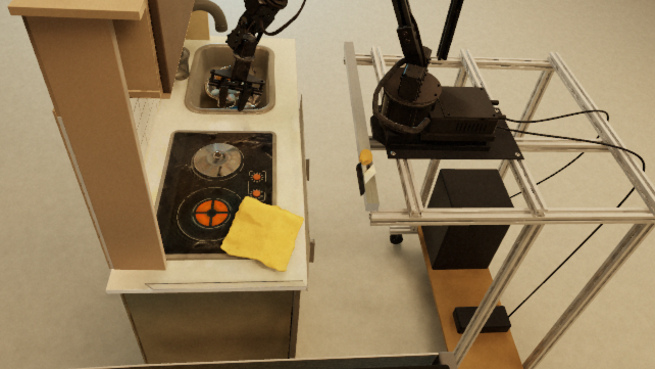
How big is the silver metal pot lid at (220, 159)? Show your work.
Real size ≈ 8.3 cm
Endpoints: (194, 159), (241, 159)
Size in the image = 241 - 194 = 47 px
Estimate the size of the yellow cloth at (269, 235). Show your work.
Real size ≈ 10.2 cm
Endpoints: (232, 223), (294, 244)
Size in the image = sqrt((294 - 232)^2 + (244 - 223)^2) = 65 px
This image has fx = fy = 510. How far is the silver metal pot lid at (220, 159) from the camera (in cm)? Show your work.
Distance = focal length * real size / size in the image = 510 * 8.3 / 47 = 90.1 cm
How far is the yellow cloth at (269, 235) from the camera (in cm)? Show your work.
Distance = focal length * real size / size in the image = 510 * 10.2 / 65 = 80.0 cm
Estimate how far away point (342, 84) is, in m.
2.233
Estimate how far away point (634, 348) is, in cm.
143.8
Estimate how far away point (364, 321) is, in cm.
142.4
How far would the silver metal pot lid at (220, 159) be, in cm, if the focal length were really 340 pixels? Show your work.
Distance = focal length * real size / size in the image = 340 * 8.3 / 47 = 60.0 cm
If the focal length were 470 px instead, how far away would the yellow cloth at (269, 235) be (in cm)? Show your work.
Distance = focal length * real size / size in the image = 470 * 10.2 / 65 = 73.8 cm
